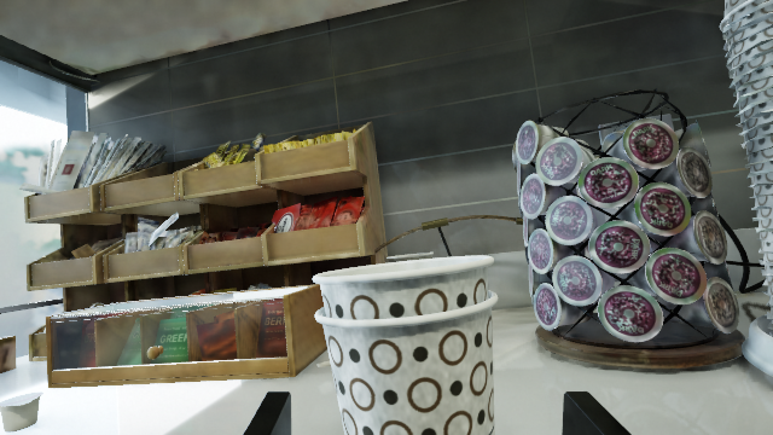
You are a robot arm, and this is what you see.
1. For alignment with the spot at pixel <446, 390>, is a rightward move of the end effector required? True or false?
true
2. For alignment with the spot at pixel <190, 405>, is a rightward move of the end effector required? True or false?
false
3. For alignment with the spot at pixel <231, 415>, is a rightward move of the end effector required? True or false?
false
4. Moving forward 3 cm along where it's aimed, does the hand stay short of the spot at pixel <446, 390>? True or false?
false
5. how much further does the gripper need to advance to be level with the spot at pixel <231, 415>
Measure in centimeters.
20.5 cm more.
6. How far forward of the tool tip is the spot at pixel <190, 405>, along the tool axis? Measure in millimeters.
It's 240 mm.
